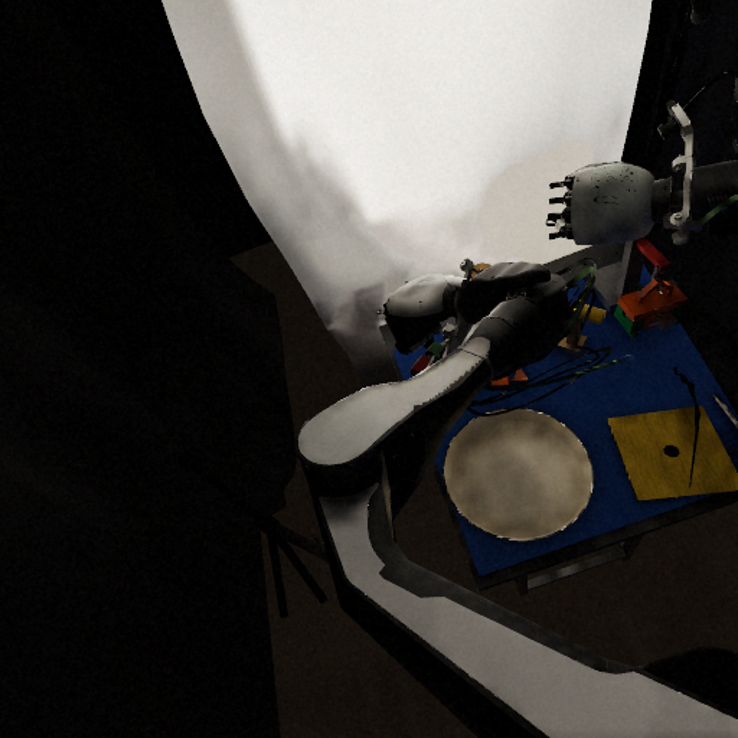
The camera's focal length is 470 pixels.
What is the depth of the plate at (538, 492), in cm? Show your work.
Real span ≈ 19.9 cm
Edges: (446, 490), (590, 461)
Span in the image = sqrt((590 - 446)^2 + (490 - 461)^2) = 147 px
Depth = focal length * real span / span in the image = 470 * 19.9 / 147 = 63.6 cm
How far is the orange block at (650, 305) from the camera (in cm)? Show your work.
Real span ≈ 7.2 cm
Edges: (642, 289), (664, 331)
Span in the image = sqrt((664 - 642)^2 + (331 - 289)^2) = 47 px
Depth = focal length * real span / span in the image = 470 * 7.2 / 47 = 72.0 cm
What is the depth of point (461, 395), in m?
0.401
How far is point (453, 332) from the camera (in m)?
0.579
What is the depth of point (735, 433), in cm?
63.2
